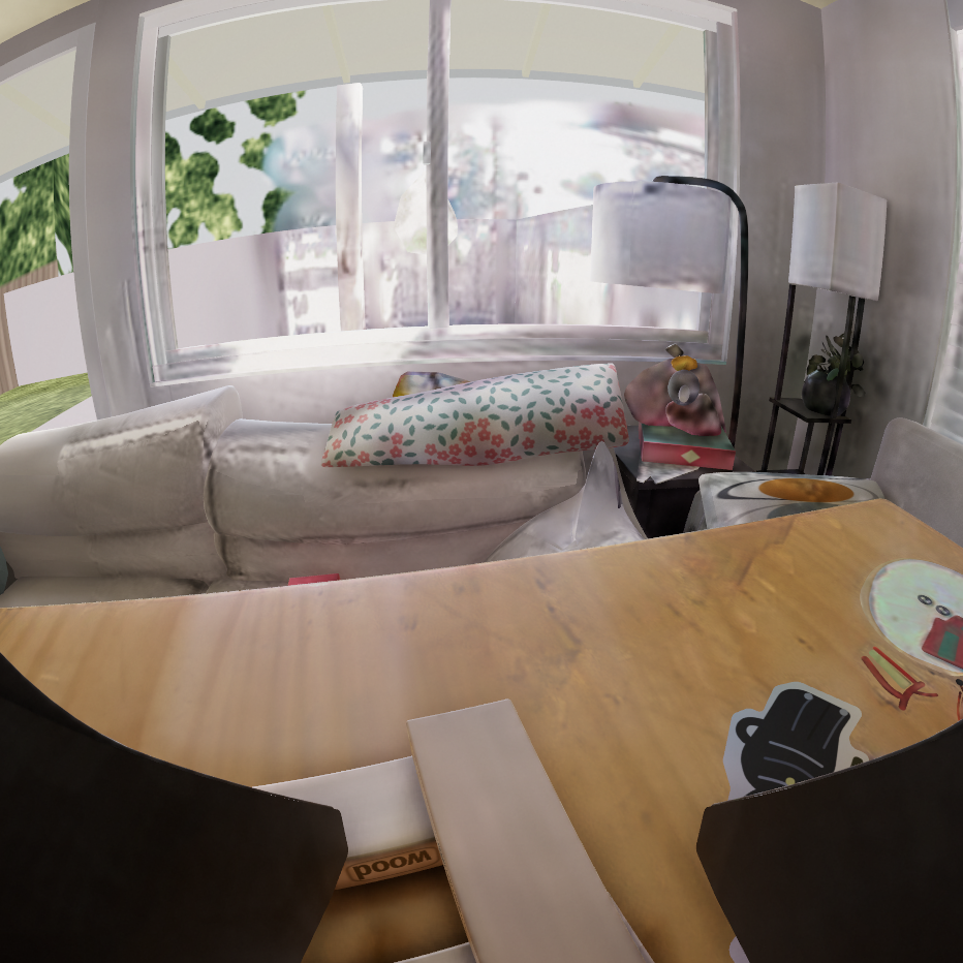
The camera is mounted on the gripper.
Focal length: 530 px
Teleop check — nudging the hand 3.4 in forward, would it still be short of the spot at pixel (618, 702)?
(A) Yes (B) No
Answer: B
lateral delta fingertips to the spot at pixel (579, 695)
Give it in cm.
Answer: 1.8 cm right
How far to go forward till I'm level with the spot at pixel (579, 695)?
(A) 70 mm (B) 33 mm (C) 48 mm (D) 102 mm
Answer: A
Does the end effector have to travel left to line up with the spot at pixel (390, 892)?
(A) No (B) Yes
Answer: B
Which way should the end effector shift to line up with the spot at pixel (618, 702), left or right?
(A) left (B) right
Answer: B
